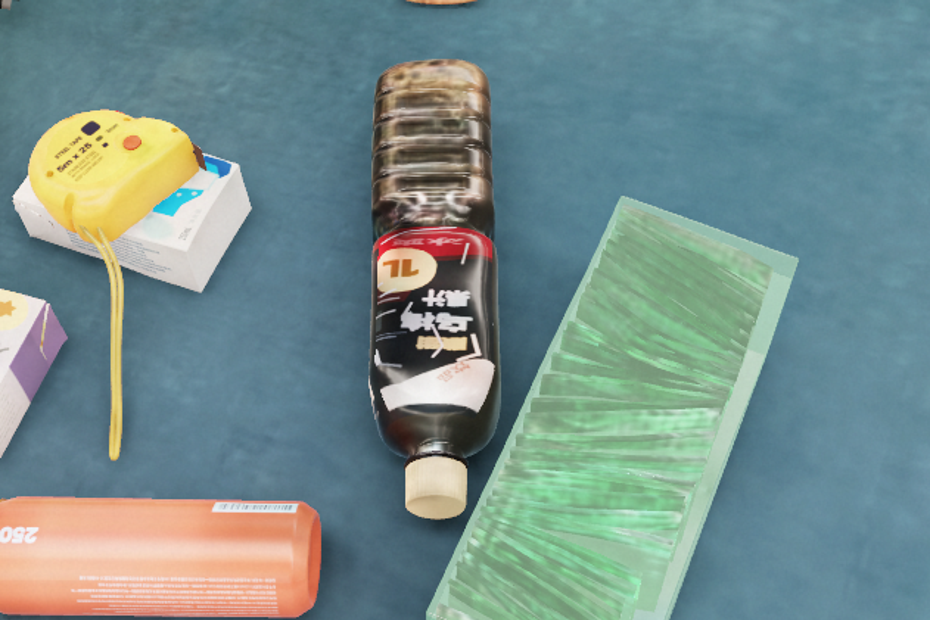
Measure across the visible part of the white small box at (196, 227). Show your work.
Actual size ≈ 7.5 cm
Edges: (146, 275), (243, 184)
Apparent size = sqrt((243 - 146)^2 + (275 - 184)^2) = 133 px
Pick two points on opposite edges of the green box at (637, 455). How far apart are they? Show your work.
Actual size ≈ 9.6 cm
Edges: (519, 412), (717, 485)
Apparent size = sqrt((717 - 519)^2 + (485 - 412)^2) = 211 px
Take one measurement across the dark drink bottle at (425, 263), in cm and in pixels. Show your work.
Actual size ≈ 6.6 cm
Edges: (371, 265), (497, 262)
Apparent size = sqrt((497 - 371)^2 + (265 - 262)^2) = 126 px
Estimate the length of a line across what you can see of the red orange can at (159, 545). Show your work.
Actual size ≈ 5.4 cm
Edges: (159, 615), (160, 499)
Apparent size = sqrt((160 - 159)^2 + (615 - 499)^2) = 116 px
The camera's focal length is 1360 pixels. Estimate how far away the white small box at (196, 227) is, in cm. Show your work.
Depth = focal length * actual size / apparent size = 1360 * 7.5 / 133 = 76.7 cm
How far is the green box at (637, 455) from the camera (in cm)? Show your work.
Depth = focal length * actual size / apparent size = 1360 * 9.6 / 211 = 61.9 cm
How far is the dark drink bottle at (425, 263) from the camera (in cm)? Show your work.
Depth = focal length * actual size / apparent size = 1360 * 6.6 / 126 = 71.2 cm
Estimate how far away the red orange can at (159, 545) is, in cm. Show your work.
Depth = focal length * actual size / apparent size = 1360 * 5.4 / 116 = 63.3 cm
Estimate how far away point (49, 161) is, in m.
0.71
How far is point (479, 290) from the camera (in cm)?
69.7
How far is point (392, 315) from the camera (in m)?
0.69
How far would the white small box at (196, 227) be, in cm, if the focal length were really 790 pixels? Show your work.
Depth = focal length * actual size / apparent size = 790 * 7.5 / 133 = 44.5 cm
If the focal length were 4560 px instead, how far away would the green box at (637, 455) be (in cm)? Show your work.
Depth = focal length * actual size / apparent size = 4560 * 9.6 / 211 = 207.5 cm
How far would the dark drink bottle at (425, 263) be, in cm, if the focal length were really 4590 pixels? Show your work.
Depth = focal length * actual size / apparent size = 4590 * 6.6 / 126 = 240.4 cm
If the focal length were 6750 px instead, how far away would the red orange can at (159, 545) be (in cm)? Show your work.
Depth = focal length * actual size / apparent size = 6750 * 5.4 / 116 = 314.2 cm
